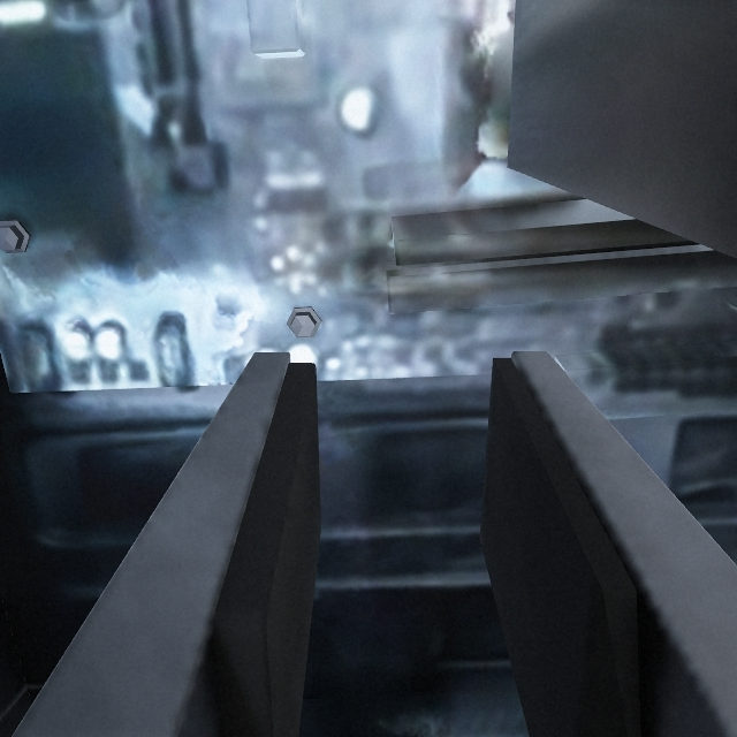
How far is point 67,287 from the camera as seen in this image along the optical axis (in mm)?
145

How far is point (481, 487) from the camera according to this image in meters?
0.17

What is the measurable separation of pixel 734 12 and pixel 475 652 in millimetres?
179

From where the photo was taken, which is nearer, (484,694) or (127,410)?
(127,410)

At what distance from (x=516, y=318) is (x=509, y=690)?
0.11 metres

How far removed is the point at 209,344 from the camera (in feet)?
0.49

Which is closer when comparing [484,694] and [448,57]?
[448,57]

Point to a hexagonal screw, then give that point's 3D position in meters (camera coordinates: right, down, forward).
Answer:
(301,328), at (-0.014, -0.008, 0.144)

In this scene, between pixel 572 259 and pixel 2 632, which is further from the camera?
pixel 2 632

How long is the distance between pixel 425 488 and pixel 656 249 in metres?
0.08

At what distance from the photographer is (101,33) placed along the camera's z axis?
128 millimetres

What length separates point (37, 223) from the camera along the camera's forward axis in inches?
5.51

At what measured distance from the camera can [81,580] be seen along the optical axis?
182 mm

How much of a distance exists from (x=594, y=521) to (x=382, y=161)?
103mm

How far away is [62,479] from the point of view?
0.17 m

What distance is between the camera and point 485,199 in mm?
137

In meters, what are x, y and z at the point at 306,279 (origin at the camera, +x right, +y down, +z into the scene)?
(-0.013, -0.019, 0.143)

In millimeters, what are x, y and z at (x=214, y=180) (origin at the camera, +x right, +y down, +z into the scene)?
(-31, -38, 136)
